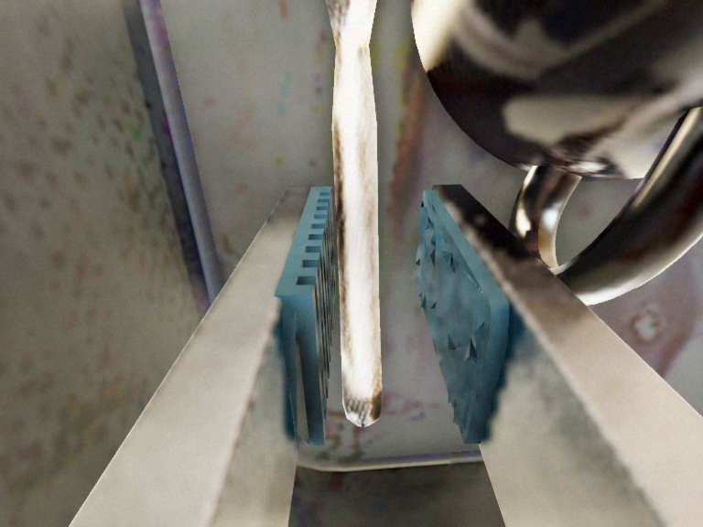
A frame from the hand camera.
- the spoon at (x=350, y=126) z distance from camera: 0.08 meters
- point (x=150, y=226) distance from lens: 0.08 meters
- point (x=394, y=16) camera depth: 0.08 meters
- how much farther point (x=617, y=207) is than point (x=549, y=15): 0.05 meters
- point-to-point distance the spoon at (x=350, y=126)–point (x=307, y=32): 0.02 meters
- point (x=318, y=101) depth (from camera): 0.09 meters
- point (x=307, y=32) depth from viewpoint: 0.08 meters
